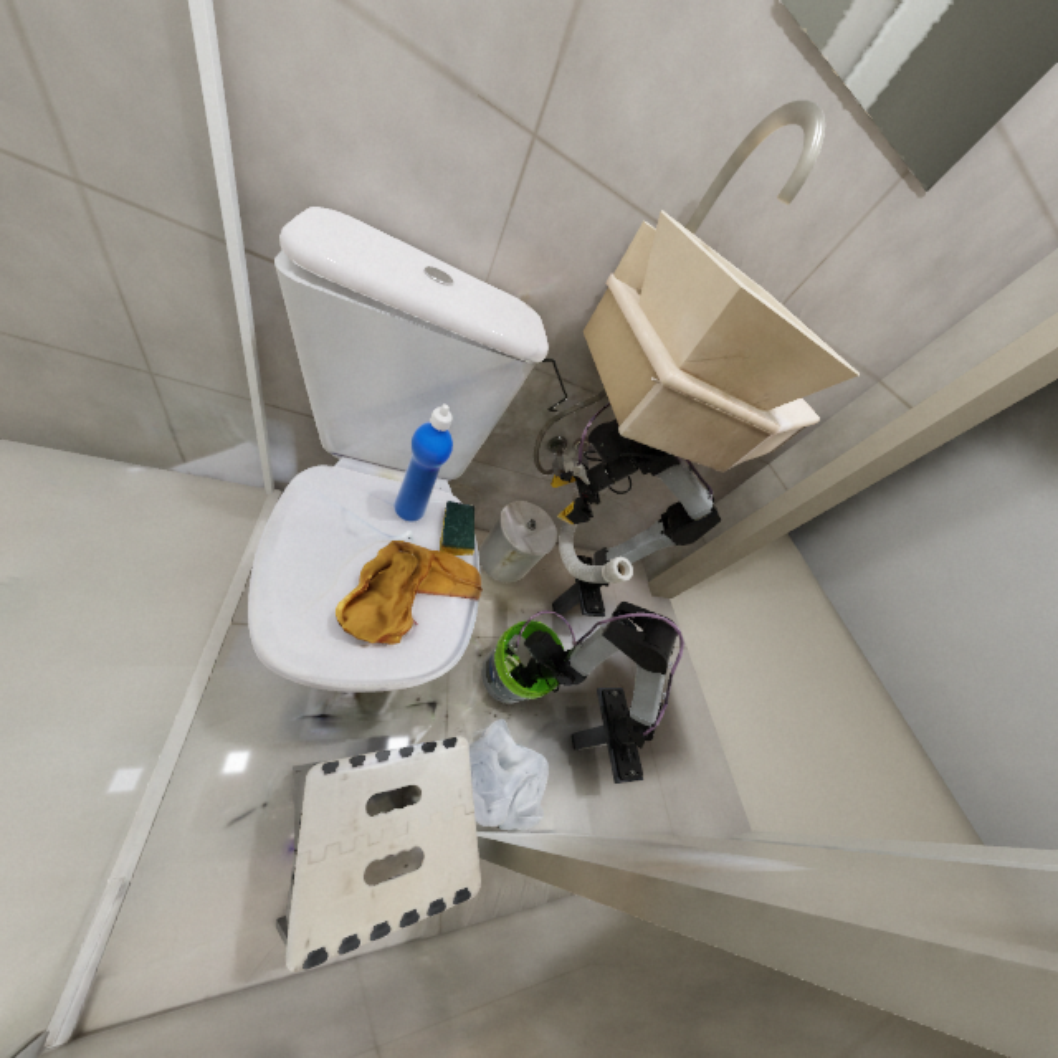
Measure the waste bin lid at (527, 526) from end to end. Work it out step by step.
True span: about 20.4 cm
Edge pixels: (506, 505), (551, 550)
Span in pixels = sqrt((551 - 506)^2 + (550 - 505)^2) = 64 px
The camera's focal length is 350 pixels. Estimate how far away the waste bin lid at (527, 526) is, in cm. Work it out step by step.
Distance from the camera = focal length * true span / span in pixels = 350 * 20.4 / 64 = 111.6 cm
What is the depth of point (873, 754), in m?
1.612
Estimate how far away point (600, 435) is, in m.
0.704
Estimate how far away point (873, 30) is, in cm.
48.0
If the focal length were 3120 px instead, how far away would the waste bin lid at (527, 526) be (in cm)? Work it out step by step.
Distance from the camera = focal length * true span / span in pixels = 3120 * 20.4 / 64 = 994.5 cm
